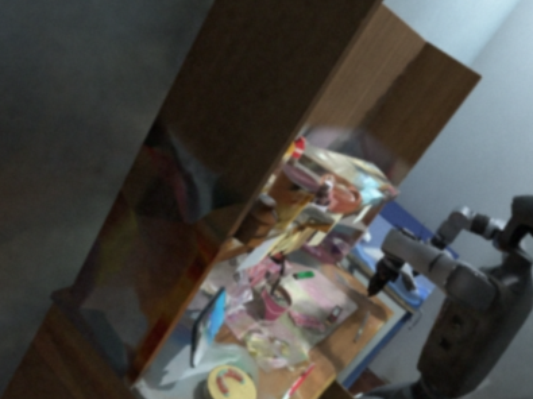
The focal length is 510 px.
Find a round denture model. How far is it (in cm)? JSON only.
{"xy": [224, 382], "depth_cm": 80.3}
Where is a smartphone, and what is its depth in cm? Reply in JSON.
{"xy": [200, 343], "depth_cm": 80.1}
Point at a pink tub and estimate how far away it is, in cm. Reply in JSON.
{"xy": [270, 314], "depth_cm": 105.0}
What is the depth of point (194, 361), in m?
0.78
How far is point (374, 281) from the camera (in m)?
1.39
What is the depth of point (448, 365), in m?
1.08
